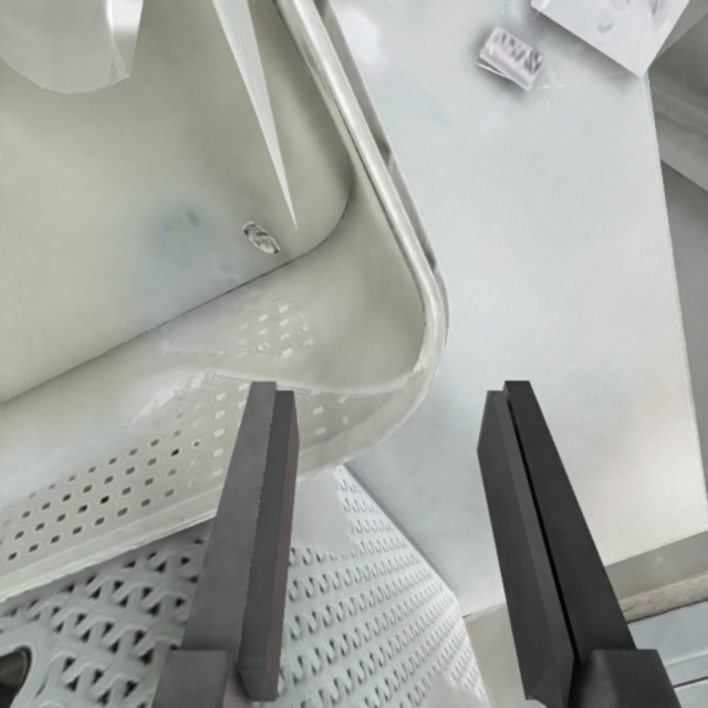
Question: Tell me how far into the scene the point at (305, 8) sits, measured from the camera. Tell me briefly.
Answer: Estimated at 3.6 inches.

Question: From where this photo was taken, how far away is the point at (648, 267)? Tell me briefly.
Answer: Roughly 10.8 inches.

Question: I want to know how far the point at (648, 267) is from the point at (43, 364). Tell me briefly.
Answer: Roughly 11.7 inches in a straight line.

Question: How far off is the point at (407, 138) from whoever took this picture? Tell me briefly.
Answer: Looks like 8.6 inches.

